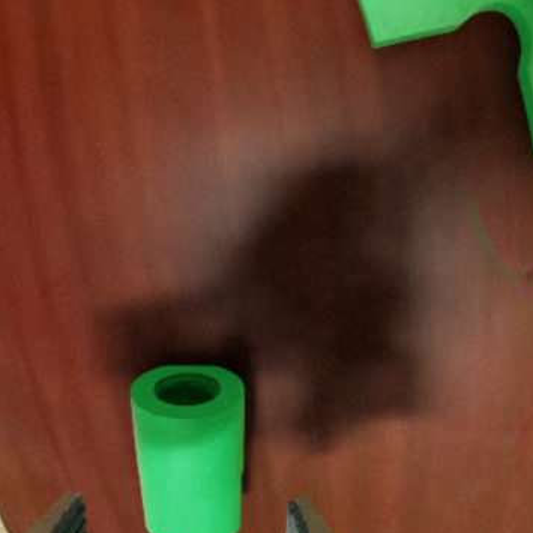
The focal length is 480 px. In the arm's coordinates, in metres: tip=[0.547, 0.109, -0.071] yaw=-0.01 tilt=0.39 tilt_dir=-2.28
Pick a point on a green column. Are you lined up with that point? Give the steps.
Green column: pixel (191, 499)
Spot straight below the gripper: (193, 500)
Offset right in the picture ≈ -0.001 m
Offset up in the picture ≈ 0.002 m
Picture right, in the arm's axes = (cos(yaw), sin(yaw)) = (cos(-0.01), sin(-0.01)) = (1.000, -0.010)
Picture up, in the arm's axes = (-sin(yaw), cos(yaw)) = (0.010, 1.000)
Move = offset right × picture right + offset up × picture up = -0.001 × (1.000, -0.010) + 0.002 × (0.010, 1.000) = (-0.001, 0.002) m
Target = tip + move = (0.547, 0.109) + (-0.001, 0.002) = (0.546, 0.111) m
Length of the move = √((-0.001)² + 0.002²) = 0.002 m
Lined up (within 0.02 m)? 0.002 < 0.02, so yes
